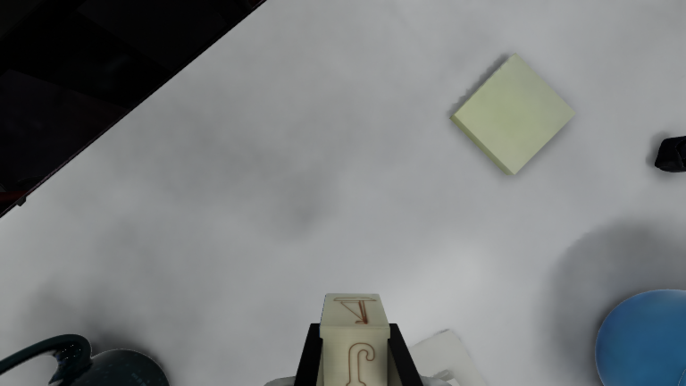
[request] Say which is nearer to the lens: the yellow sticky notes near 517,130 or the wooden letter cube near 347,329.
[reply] wooden letter cube
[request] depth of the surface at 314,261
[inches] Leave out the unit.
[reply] 7.7
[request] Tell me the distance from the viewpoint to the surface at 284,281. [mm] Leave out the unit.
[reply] 196
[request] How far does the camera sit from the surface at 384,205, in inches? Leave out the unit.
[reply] 7.7
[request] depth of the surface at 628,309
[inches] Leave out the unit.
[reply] 7.2
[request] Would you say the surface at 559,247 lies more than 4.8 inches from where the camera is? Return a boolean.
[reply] true
